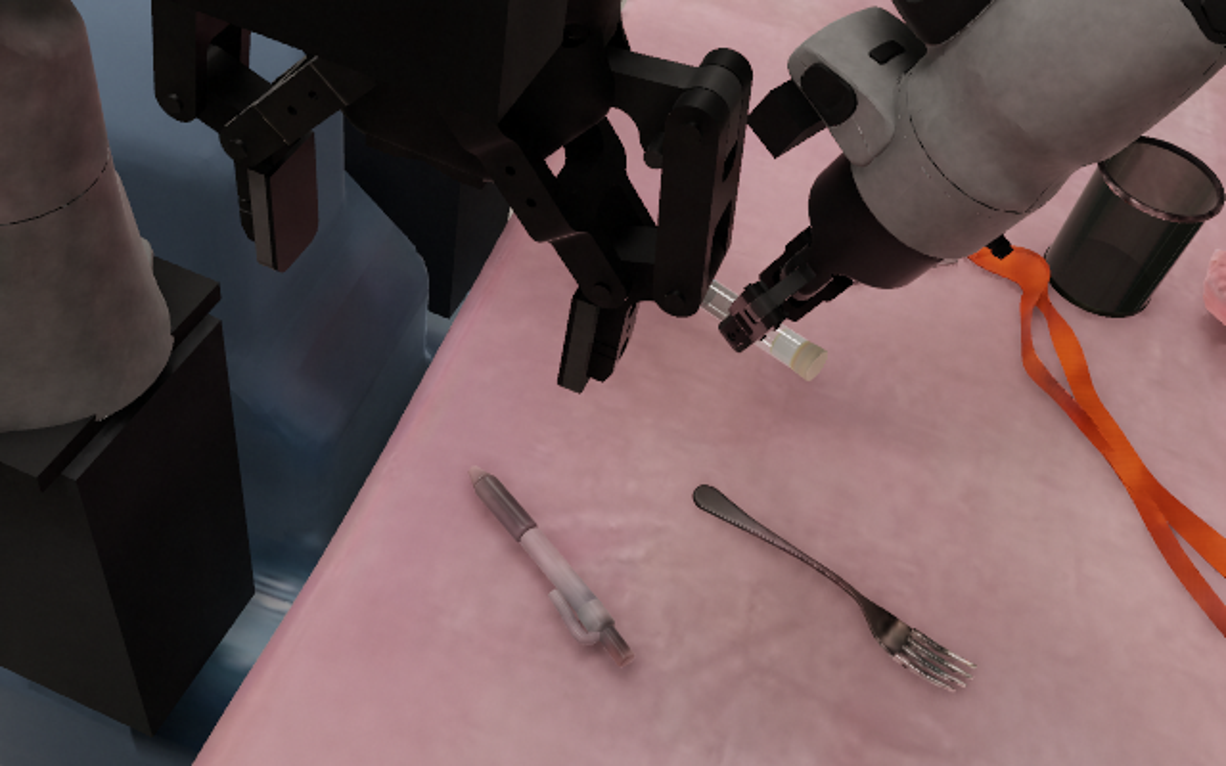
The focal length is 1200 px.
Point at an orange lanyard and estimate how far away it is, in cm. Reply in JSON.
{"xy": [1167, 512], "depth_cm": 76.3}
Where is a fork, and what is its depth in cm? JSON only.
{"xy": [882, 621], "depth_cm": 67.5}
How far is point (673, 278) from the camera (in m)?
0.28
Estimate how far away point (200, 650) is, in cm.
93.2
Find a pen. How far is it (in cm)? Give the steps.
Location: (566, 581)
Edges: (473, 467), (622, 666)
Size in the image = sqrt((622 - 473)**2 + (666 - 467)**2) = 249 px
True size ~ 14.4 cm
Depth = focal length * true size / size in the image = 1200 * 14.4 / 249 = 69.4 cm
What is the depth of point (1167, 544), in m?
0.74
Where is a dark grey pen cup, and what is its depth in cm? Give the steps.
Location: (1138, 240)
Edges: (1070, 302), (1187, 151)
Size in the image = sqrt((1187 - 1070)**2 + (302 - 151)**2) = 191 px
True size ~ 13.3 cm
Depth = focal length * true size / size in the image = 1200 * 13.3 / 191 = 83.6 cm
